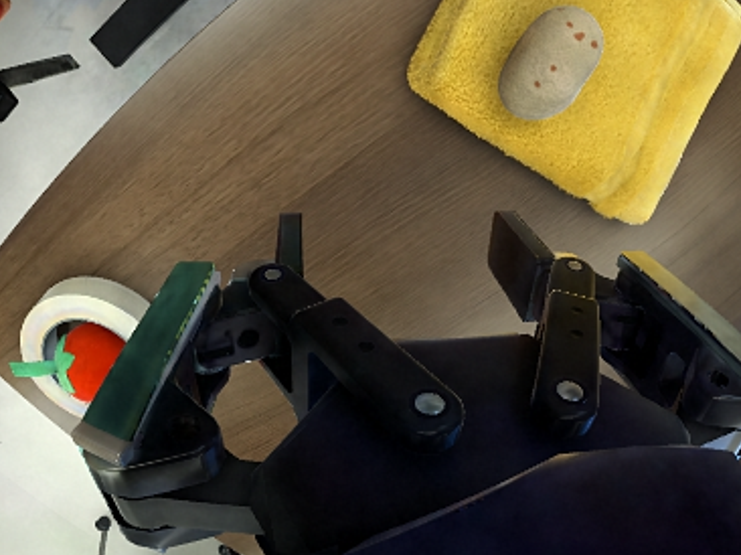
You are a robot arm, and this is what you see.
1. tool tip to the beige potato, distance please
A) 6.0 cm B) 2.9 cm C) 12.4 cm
C) 12.4 cm
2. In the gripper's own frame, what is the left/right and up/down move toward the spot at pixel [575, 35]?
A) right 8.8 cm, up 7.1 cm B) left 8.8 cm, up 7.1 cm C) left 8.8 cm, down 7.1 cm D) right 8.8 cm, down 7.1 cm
A) right 8.8 cm, up 7.1 cm
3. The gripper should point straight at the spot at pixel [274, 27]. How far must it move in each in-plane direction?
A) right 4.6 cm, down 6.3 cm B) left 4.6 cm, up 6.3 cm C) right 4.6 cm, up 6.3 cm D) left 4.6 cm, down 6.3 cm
B) left 4.6 cm, up 6.3 cm
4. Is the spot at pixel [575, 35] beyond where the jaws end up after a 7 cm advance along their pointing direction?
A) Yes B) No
B) No
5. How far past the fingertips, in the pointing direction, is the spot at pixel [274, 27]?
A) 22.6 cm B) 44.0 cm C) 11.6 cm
C) 11.6 cm
